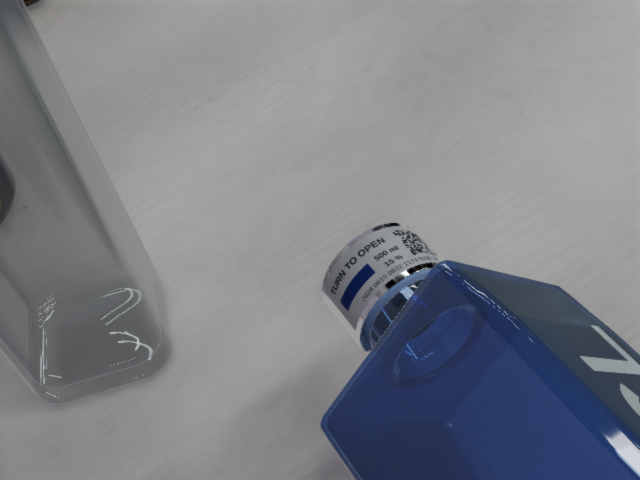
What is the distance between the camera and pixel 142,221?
370 millimeters
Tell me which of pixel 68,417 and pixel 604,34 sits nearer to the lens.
Pixel 68,417
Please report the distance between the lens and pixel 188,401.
306 millimeters
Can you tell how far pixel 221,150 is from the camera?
393 millimeters
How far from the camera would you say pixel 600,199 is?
338 millimeters
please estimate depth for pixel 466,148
369 millimeters
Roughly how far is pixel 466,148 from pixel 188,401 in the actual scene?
166 millimeters
